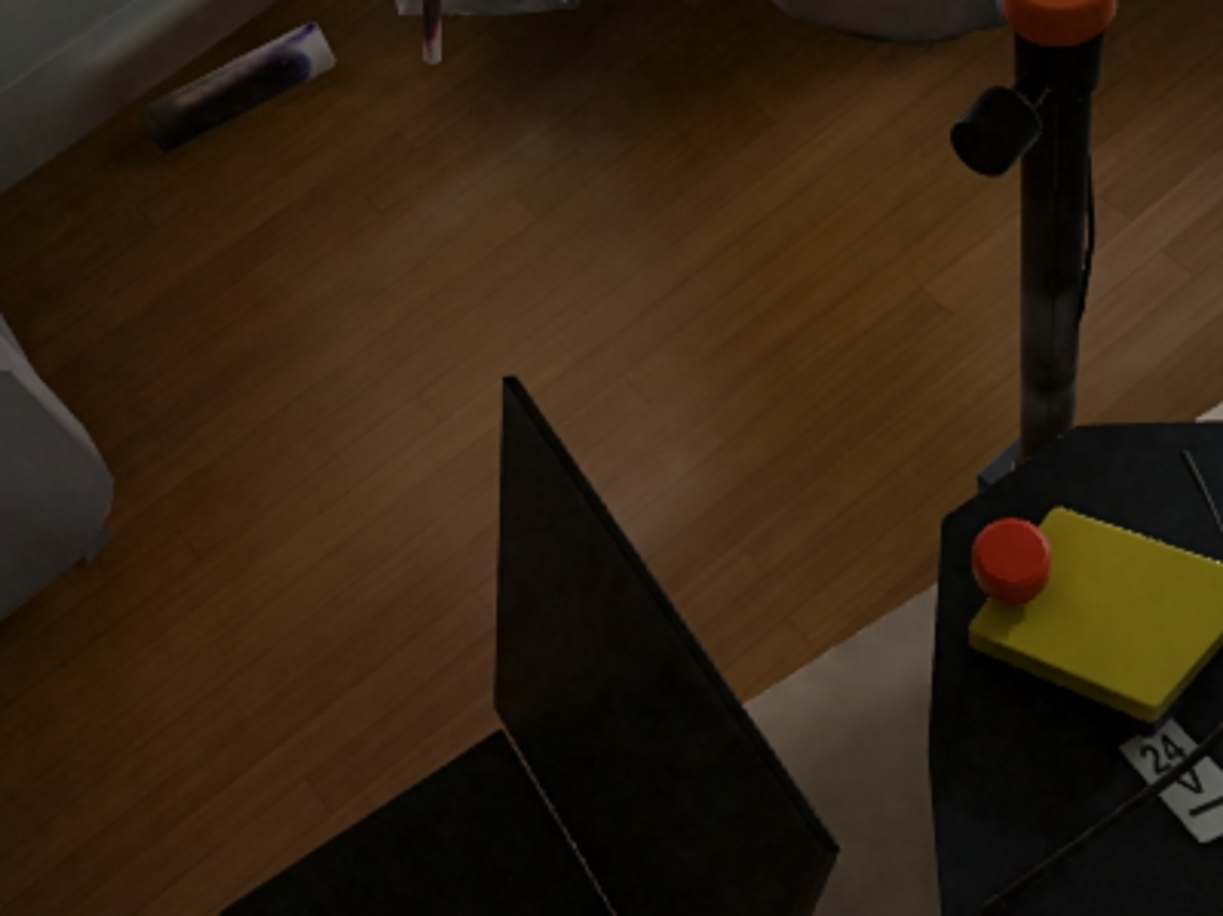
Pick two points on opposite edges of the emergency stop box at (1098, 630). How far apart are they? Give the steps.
Physical size ≈ 12.7 cm
Endpoints: (975, 573), (1204, 679)
Size in the image = √((1204 - 975)² + (679 - 573)²) = 252 px
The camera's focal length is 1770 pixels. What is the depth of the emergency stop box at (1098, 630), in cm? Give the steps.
Distance = focal length · physical size / size in the image = 1770 · 12.7 / 252 = 89.2 cm
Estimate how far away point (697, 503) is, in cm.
200.5
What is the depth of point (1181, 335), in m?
2.00
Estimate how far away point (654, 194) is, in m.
2.25
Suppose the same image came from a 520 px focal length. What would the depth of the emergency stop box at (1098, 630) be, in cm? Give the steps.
Distance = focal length · physical size / size in the image = 520 · 12.7 / 252 = 26.2 cm
